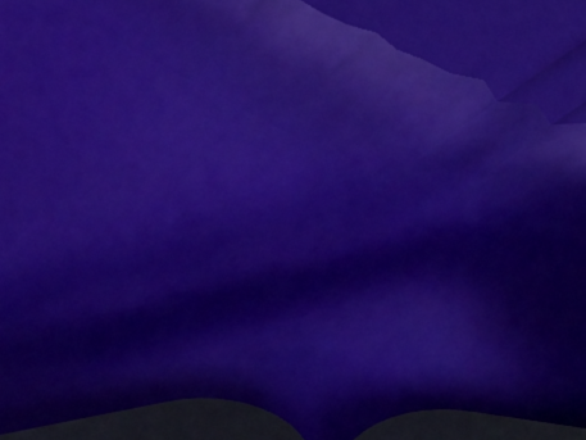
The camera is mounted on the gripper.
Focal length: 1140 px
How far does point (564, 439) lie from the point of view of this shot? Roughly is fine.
approx. 12 cm
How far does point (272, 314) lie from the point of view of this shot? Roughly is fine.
approx. 14 cm
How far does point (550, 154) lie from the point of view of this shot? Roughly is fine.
approx. 13 cm
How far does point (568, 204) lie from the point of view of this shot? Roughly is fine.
approx. 13 cm
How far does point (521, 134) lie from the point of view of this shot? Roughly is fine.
approx. 13 cm
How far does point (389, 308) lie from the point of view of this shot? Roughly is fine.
approx. 14 cm
